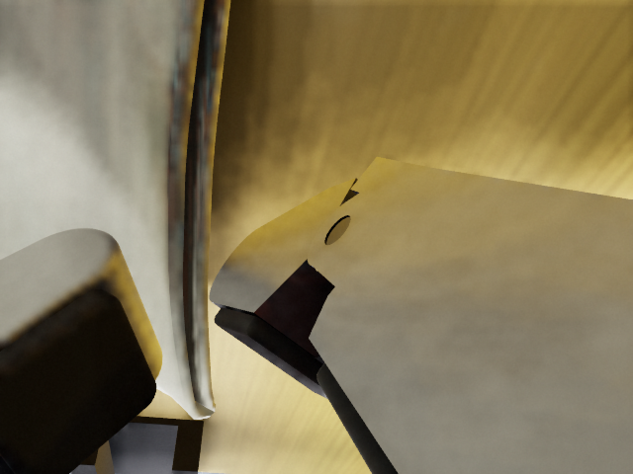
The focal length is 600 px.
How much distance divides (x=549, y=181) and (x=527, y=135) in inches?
0.66

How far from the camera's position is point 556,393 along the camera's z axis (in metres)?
0.029

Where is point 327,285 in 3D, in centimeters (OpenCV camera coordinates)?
(0.1, 0.6, 7.0)

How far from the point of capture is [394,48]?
0.361ft

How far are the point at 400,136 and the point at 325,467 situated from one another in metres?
0.229

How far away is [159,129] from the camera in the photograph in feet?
0.284

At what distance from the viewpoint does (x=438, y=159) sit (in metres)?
0.132

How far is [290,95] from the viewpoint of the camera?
118mm

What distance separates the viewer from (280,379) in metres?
0.223

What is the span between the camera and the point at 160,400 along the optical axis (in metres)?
0.239

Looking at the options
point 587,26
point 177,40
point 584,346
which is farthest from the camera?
point 587,26

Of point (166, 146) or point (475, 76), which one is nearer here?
point (166, 146)

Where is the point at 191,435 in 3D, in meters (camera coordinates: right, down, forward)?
(-0.052, 0.083, 0.251)

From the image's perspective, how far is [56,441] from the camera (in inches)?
3.05

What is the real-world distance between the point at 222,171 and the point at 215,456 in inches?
7.97

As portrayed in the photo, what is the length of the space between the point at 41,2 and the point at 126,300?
0.154 ft

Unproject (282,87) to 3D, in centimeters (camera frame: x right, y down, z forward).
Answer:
(-0.7, -2.9, 11.7)

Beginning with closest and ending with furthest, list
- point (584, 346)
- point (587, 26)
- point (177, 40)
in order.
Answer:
point (584, 346)
point (177, 40)
point (587, 26)

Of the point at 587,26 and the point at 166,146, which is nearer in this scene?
the point at 166,146

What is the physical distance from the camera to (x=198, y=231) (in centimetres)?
9.8

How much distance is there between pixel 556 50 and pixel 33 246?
0.312 ft

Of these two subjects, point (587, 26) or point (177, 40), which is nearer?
point (177, 40)

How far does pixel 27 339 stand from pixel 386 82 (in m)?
0.078
